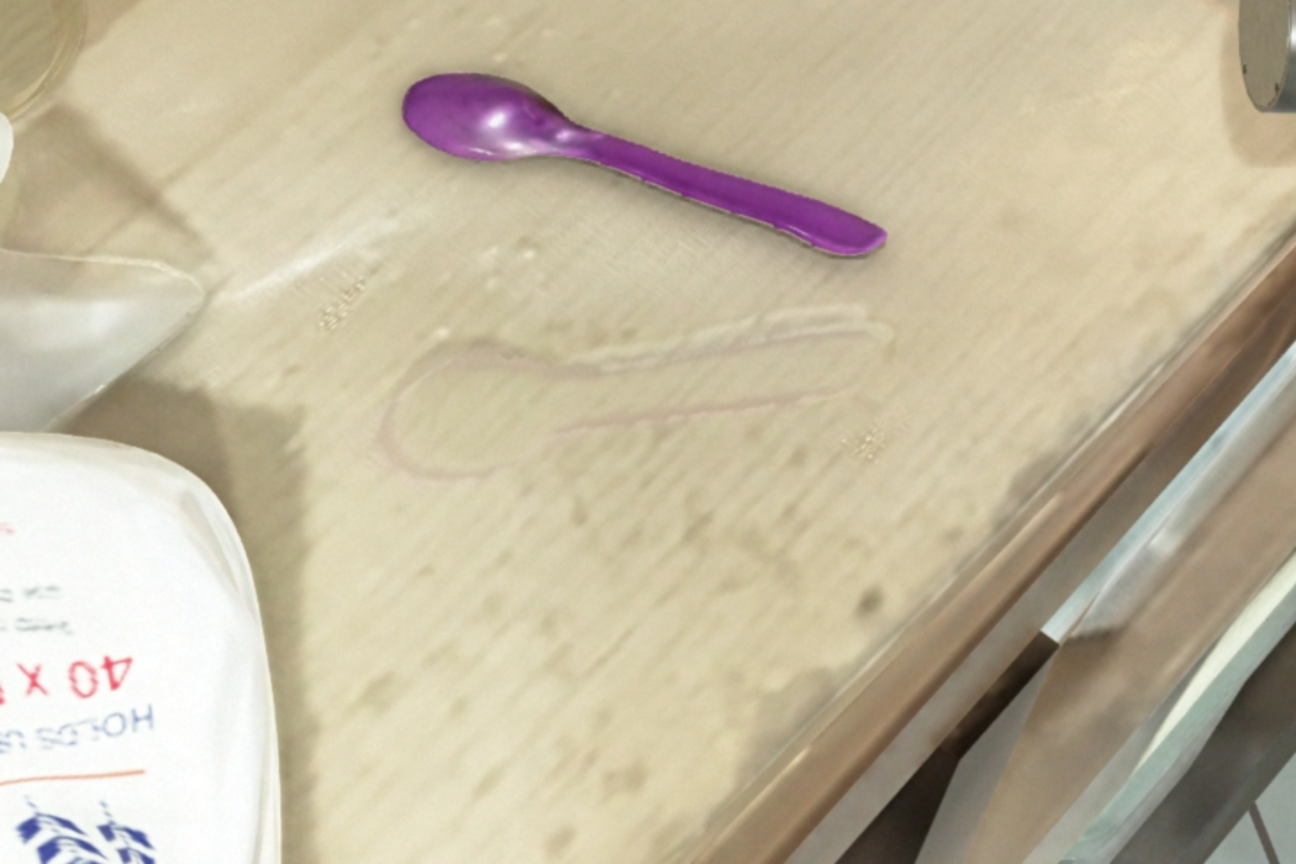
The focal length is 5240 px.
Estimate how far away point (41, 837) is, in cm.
156.3
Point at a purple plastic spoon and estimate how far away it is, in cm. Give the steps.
Pixel: (440, 113)
Endpoints: (404, 97), (844, 210)
Apparent size = √((844 − 404)² + (210 − 97)²) = 454 px
Actual size ≈ 16.3 cm
Depth = focal length × actual size / apparent size = 5240 × 16.3 / 454 = 188.1 cm
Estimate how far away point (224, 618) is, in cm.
164.6
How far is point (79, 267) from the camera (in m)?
1.81
